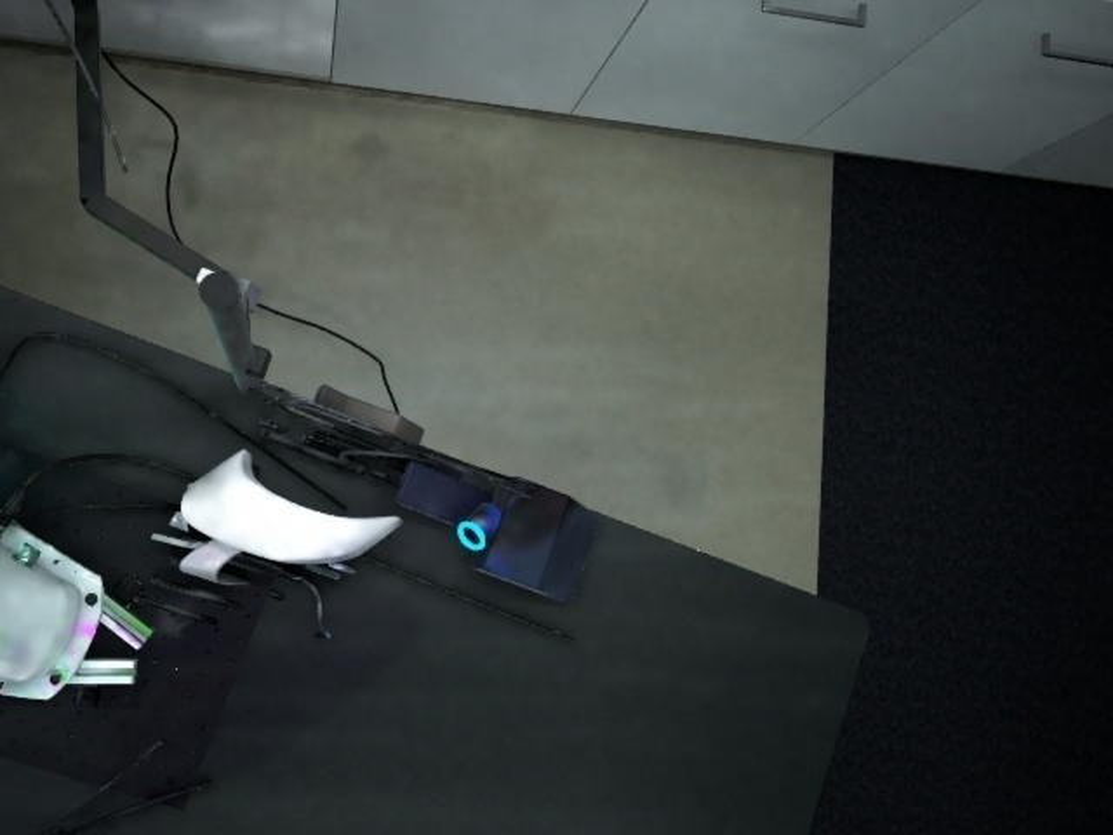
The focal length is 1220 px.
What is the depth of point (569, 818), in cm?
141.6
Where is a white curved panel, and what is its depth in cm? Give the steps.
Location: (247, 524)
Opposite edges: (182, 496), (356, 573)
Size in the image = sqrt((356 - 182)**2 + (573 - 496)**2) = 190 px
Actual size ~ 20.4 cm
Depth = focal length * actual size / size in the image = 1220 * 20.4 / 190 = 131.0 cm
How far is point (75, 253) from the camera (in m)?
2.271
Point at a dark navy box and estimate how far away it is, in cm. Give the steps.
Location: (446, 493)
Opposite edges: (435, 518), (452, 476)
Size in the image = sqrt((452 - 435)**2 + (518 - 476)**2) = 45 px
Actual size ~ 4.9 cm
Depth = focal length * actual size / size in the image = 1220 * 4.9 / 45 = 132.8 cm
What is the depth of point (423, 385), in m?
2.388
